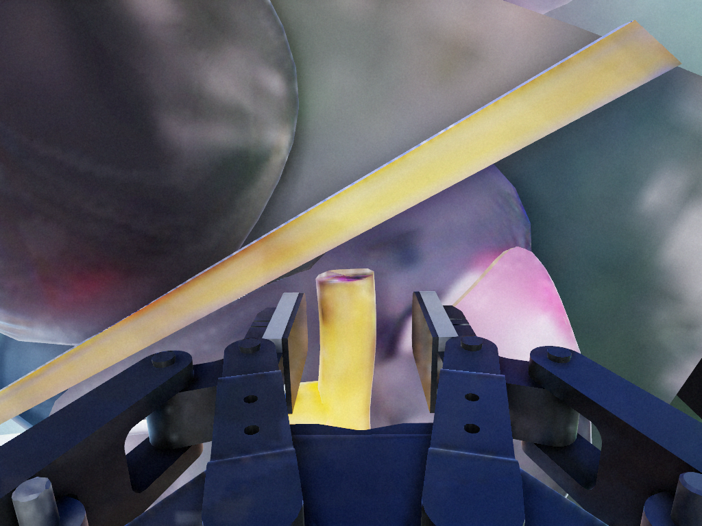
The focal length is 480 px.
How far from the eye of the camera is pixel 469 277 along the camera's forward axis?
0.506 feet

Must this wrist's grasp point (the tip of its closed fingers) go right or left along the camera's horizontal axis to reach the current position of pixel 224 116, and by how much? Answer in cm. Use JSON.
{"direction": "left", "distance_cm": 4.2}

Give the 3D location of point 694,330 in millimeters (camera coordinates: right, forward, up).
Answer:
(124, 173, -24)

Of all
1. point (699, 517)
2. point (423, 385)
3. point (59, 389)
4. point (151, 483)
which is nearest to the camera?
point (699, 517)

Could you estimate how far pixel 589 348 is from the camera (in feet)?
0.585

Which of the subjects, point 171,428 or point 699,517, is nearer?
point 699,517

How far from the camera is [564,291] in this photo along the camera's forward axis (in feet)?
0.563

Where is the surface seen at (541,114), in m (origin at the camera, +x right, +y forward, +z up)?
(0.052, 0.131, 0.041)

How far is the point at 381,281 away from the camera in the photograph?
16.1 cm

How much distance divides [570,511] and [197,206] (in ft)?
0.419

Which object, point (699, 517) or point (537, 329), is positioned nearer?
point (699, 517)

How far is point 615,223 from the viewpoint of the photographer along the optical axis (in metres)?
0.163

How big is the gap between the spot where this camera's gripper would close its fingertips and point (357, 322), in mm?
3

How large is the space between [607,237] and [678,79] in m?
0.053

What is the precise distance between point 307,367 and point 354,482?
10.3 centimetres

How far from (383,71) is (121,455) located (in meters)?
0.128

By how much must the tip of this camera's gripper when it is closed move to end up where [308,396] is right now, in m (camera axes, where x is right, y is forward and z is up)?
(-0.018, 0.012, -0.026)

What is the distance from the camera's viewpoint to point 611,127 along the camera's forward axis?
154mm

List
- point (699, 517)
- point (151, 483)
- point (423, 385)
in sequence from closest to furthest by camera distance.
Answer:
point (699, 517), point (151, 483), point (423, 385)

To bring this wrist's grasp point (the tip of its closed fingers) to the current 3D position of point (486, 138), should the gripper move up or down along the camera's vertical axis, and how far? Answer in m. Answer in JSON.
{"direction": "up", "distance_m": 0.055}

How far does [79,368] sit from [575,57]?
18.6 centimetres

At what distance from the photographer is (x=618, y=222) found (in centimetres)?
16.3

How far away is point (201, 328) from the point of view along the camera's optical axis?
172 mm

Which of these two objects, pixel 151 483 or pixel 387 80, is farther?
pixel 387 80

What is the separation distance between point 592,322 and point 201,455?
0.157 meters

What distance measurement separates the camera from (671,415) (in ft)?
0.281

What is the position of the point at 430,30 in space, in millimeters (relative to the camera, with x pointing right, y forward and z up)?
(25, 149, 73)
